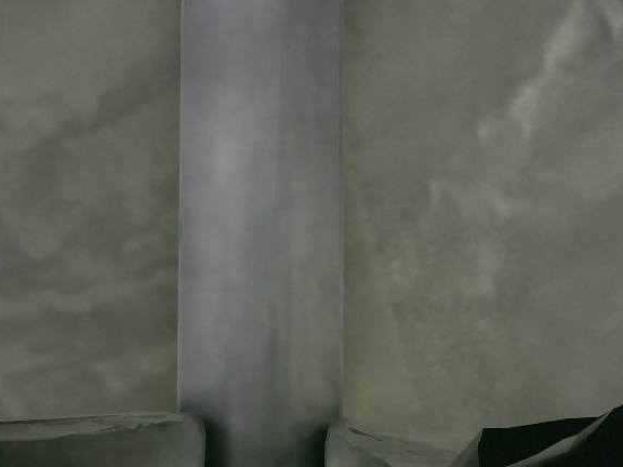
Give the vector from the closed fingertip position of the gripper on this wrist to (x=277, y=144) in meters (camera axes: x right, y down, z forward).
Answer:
(0.002, -0.024, 0.006)

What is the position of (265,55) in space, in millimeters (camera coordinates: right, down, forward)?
(-5, -18, 93)

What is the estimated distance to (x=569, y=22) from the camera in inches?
5.92

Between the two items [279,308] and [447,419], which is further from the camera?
[447,419]

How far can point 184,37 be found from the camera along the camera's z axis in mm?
95

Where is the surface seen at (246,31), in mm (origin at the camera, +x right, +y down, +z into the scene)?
(-7, -21, 94)

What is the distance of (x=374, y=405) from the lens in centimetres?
14.2

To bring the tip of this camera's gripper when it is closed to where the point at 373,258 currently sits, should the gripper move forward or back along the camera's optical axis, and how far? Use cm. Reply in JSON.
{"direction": "forward", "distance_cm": 5.9}

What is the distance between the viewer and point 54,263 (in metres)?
0.144

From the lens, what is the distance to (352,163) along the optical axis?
5.78 inches

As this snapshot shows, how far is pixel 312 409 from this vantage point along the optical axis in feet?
0.291

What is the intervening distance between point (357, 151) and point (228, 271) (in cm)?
6.2

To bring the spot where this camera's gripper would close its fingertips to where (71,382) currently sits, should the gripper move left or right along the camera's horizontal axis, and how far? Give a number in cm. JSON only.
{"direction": "left", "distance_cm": 3.2}

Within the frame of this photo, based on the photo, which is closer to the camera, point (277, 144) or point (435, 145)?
point (277, 144)

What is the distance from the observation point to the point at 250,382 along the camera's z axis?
8.8 centimetres

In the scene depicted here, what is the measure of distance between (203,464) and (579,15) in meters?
0.101

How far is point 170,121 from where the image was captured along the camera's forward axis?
0.484 feet

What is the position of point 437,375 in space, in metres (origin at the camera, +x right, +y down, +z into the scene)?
(0.019, 0.022, 0.142)

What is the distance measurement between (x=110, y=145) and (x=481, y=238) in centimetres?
6.1

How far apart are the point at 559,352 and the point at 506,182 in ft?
0.092

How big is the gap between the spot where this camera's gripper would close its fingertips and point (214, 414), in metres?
0.005

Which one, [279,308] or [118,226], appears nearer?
[279,308]

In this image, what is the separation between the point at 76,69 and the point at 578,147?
0.268 ft

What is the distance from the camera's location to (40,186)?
0.479 ft
